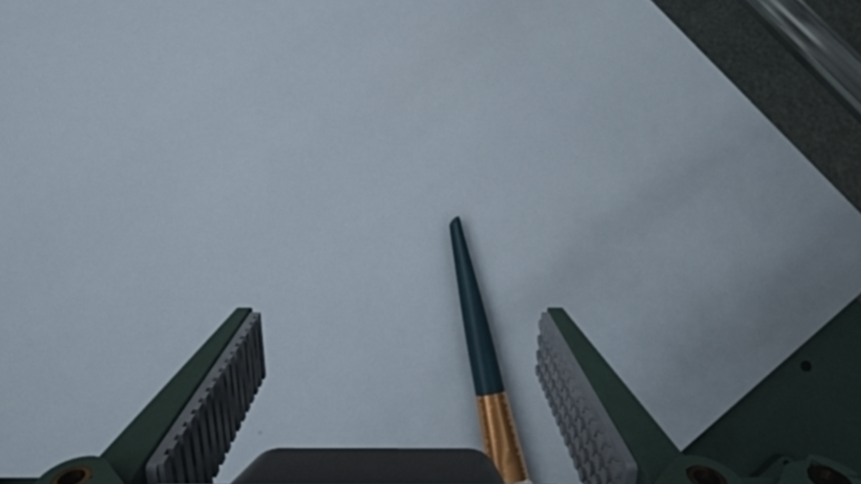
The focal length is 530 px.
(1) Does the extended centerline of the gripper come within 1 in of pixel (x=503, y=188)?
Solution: no
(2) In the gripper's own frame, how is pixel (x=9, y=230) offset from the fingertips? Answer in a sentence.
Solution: Measured from the fingertips in the tool frame, pixel (x=9, y=230) lies 24.5 cm left, 1.2 cm down and 15.4 cm forward.
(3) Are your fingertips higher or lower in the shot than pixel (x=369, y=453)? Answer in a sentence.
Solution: The fingertips are higher in the shot.
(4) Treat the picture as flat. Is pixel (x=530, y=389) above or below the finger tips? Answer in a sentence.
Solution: In the picture, pixel (x=530, y=389) is below the finger tips.
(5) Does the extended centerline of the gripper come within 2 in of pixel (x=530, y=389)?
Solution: no
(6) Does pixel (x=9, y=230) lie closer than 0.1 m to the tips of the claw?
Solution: no
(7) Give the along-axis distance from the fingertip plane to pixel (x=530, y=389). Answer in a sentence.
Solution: Counting only the direction the gripper points, pixel (x=530, y=389) is ahead of the jaw tips by 10.2 cm.
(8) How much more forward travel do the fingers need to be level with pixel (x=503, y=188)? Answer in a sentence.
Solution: Moving straight along its axis, the tool tip reaches the level of pixel (x=503, y=188) after 15.5 cm.
